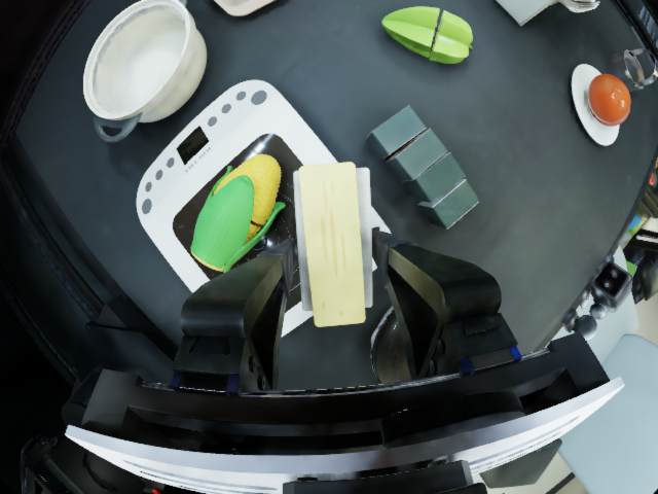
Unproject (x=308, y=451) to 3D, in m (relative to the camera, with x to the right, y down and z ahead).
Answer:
(-0.006, 0.060, 0.069)

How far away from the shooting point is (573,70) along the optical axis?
19.7 centimetres

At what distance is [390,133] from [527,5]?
8.55 inches

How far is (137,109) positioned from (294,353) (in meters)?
0.25

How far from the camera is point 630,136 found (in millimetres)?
207

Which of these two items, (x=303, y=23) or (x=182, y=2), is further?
(x=303, y=23)

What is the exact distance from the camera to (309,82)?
8.30 inches

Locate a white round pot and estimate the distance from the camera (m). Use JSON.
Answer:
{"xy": [120, 66], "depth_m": 0.190}

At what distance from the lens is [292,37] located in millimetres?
202

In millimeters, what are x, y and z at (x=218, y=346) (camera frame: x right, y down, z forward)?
(-30, 27, 71)

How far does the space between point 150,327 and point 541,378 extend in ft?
0.99

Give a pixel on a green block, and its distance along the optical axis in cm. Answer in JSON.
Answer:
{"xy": [444, 175], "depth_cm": 19.0}

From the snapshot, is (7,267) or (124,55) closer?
(124,55)

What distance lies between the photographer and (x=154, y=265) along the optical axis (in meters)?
0.24

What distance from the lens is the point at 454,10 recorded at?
0.630 feet

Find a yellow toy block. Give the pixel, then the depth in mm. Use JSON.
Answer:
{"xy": [328, 301], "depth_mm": 131}

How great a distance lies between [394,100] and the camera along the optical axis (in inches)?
8.40

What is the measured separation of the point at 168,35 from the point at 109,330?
29.5cm

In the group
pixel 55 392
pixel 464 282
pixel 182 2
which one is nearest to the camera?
pixel 464 282

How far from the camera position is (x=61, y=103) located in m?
0.20
